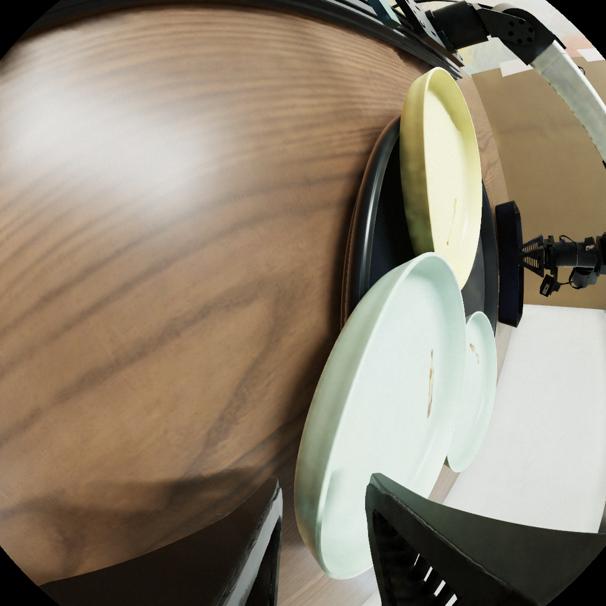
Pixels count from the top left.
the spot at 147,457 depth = 7.8 centimetres
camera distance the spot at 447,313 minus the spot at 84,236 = 11.3 centimetres
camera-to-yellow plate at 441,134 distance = 17.0 centimetres
